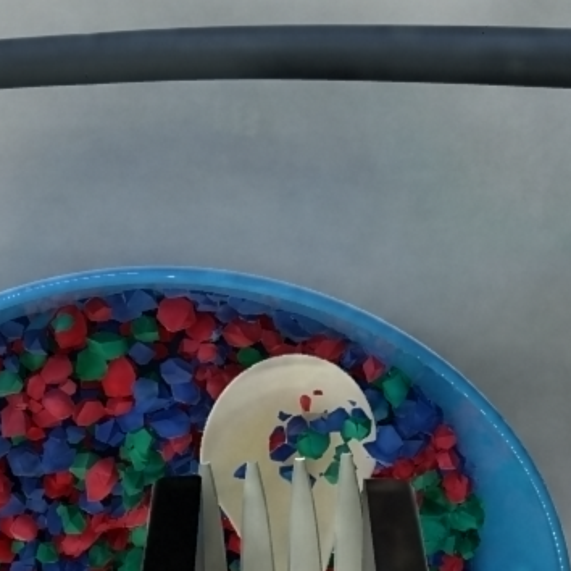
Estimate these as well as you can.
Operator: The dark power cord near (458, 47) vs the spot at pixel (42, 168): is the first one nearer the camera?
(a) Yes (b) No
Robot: a
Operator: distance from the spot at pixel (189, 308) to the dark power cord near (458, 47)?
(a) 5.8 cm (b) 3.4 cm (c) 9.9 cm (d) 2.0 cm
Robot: c
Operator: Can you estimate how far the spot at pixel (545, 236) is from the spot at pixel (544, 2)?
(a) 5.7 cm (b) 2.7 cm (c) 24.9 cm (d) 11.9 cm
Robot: a
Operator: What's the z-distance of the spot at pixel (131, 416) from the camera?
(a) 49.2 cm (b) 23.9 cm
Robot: b
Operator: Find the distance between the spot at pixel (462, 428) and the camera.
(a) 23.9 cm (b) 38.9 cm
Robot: a
